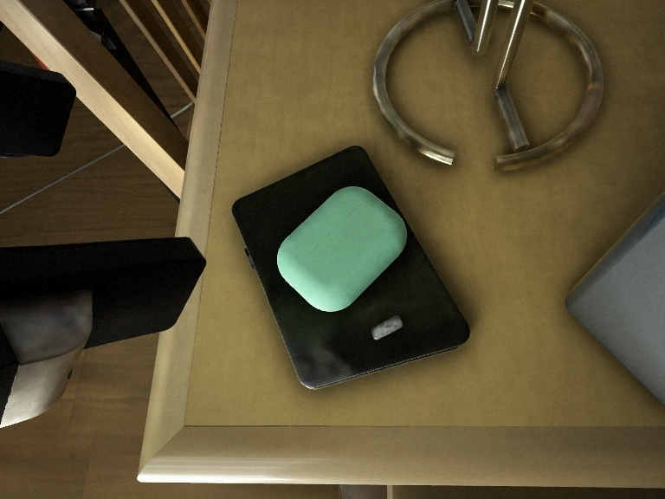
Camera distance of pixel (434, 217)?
About 10.1 inches
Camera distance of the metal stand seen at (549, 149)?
About 10.1 inches
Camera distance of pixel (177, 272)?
About 3.6 inches
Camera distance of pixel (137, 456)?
About 38.1 inches
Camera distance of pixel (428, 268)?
About 9.0 inches
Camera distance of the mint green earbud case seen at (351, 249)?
About 8.4 inches
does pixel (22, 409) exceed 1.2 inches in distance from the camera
Yes
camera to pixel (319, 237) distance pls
About 8.6 inches
